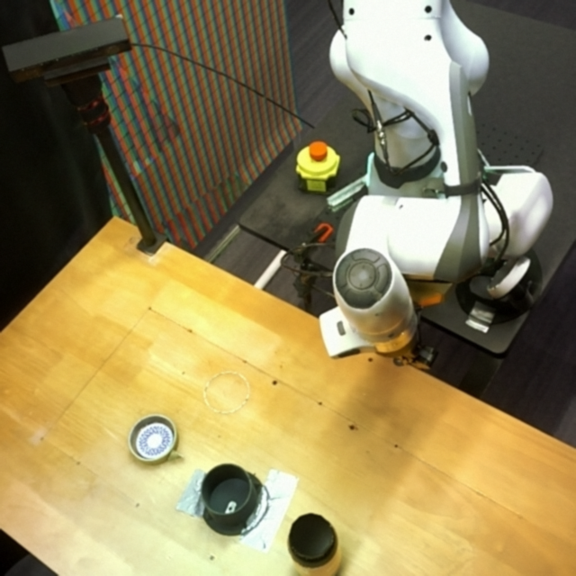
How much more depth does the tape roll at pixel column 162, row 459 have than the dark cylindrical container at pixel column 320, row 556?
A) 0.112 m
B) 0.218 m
B)
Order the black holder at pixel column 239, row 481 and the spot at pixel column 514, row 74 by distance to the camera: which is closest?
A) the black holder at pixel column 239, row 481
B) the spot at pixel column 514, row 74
A)
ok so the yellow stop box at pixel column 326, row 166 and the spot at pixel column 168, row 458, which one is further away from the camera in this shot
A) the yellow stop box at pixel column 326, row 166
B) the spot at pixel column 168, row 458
A)
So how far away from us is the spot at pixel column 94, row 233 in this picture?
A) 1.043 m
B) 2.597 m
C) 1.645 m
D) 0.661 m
C)
